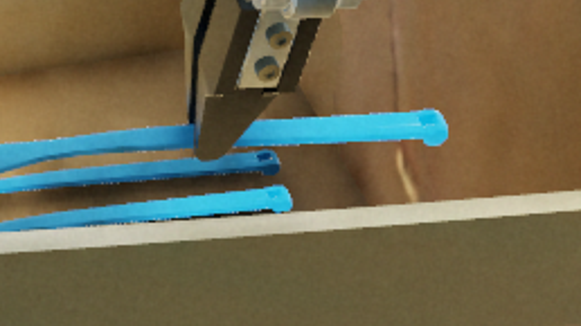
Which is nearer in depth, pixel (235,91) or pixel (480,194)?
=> Pixel (235,91) is the nearer one.
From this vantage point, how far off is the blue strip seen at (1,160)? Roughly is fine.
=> 0.36m, roughly.
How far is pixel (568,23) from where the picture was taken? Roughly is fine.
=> Its depth is about 0.39m.
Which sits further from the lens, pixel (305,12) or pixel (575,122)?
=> That would be pixel (575,122).
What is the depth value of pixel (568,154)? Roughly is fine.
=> About 0.40m from the camera.
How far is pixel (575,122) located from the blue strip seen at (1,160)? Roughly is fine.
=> Looks like 0.15m.
